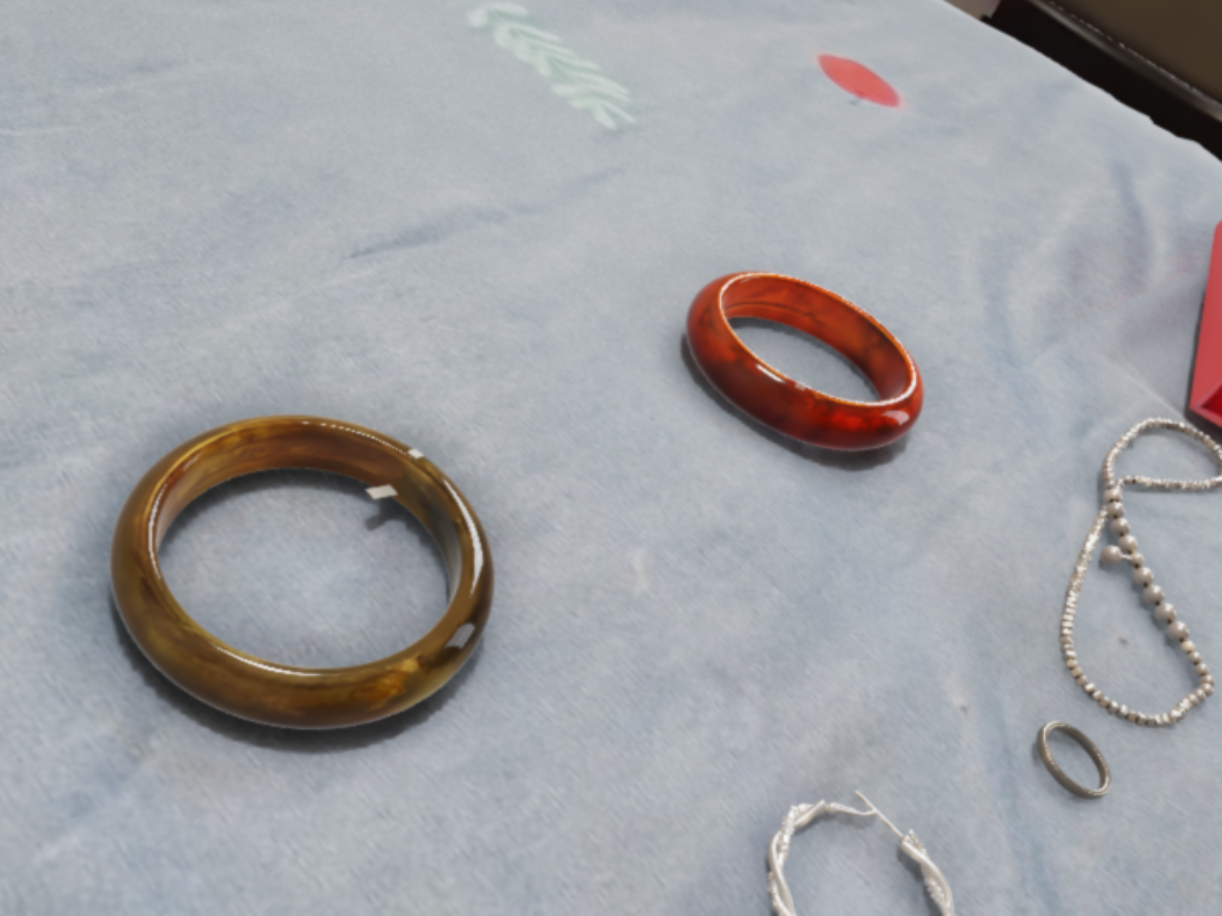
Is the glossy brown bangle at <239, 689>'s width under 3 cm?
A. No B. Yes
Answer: A
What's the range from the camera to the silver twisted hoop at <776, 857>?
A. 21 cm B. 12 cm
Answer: A
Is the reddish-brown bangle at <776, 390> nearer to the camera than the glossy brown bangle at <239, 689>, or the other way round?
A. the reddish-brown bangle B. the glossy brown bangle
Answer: B
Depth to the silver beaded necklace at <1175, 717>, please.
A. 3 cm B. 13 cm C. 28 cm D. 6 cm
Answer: C
